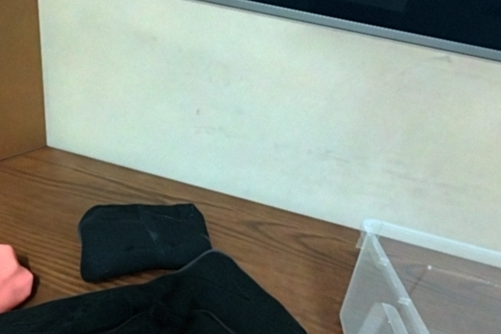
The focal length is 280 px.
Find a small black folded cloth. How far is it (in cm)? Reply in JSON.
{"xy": [101, 233], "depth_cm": 34.7}
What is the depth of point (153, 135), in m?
0.610
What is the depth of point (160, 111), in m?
0.588
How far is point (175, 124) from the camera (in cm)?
59.2
